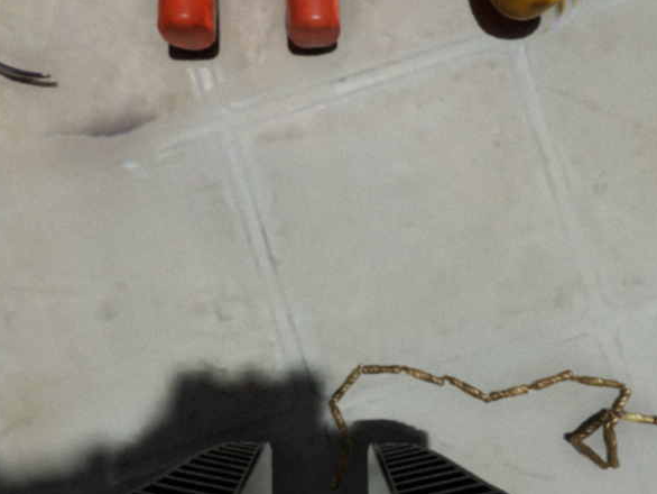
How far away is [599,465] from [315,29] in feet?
0.500

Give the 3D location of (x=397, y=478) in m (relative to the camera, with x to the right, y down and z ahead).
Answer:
(0.014, 0.048, 0.110)

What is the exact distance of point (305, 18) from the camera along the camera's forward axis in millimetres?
147

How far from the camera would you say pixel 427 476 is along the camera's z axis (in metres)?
0.110

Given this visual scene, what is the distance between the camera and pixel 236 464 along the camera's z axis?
118mm

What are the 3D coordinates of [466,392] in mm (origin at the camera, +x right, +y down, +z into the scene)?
(42, 44, 162)

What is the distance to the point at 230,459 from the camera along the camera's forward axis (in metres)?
0.119

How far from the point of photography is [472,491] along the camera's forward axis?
0.105 meters

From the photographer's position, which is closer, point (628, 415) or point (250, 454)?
point (250, 454)

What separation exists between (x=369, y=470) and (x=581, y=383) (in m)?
0.074

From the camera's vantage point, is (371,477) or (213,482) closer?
(213,482)

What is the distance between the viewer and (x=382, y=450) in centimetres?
12.5

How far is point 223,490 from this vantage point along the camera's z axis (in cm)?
10.4

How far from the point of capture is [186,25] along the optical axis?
5.68 inches

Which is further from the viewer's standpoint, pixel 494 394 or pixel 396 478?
pixel 494 394

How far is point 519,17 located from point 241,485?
0.141m
